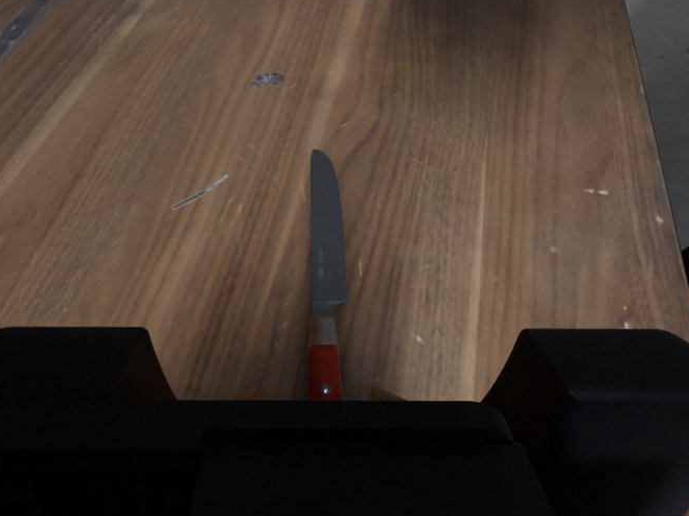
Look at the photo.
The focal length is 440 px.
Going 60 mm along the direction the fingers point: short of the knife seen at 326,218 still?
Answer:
yes
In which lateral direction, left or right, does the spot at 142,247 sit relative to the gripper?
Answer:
Left.
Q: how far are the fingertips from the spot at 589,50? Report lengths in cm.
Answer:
Looks like 33.5 cm.
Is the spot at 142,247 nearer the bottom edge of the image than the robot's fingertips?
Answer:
No.
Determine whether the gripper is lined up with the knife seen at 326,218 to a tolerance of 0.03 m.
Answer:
yes
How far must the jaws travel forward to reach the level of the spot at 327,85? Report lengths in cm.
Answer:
21.2 cm from the fingertips.
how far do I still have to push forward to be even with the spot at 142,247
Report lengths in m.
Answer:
The spot at 142,247 is 0.100 m ahead.
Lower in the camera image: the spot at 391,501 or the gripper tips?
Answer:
In the camera image, the spot at 391,501 appears lower than the gripper tips.
